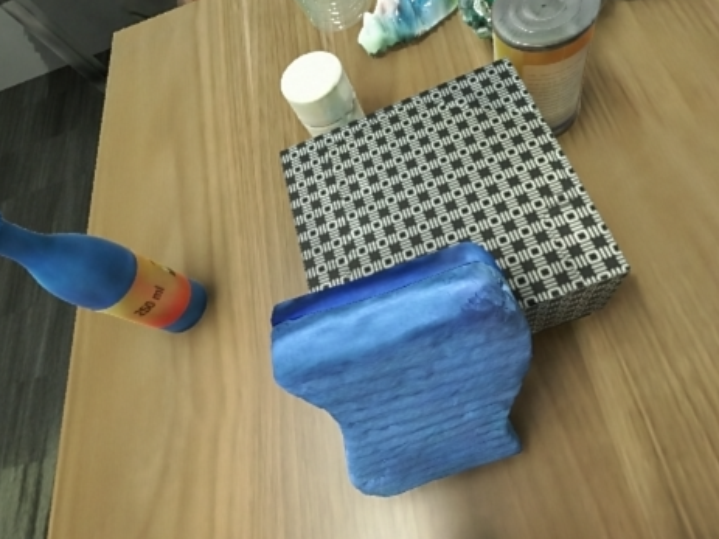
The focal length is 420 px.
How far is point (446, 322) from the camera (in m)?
0.099
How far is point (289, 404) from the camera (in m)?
0.213
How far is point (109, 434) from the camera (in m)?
0.229
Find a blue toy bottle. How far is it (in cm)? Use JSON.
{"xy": [151, 289], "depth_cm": 20.7}
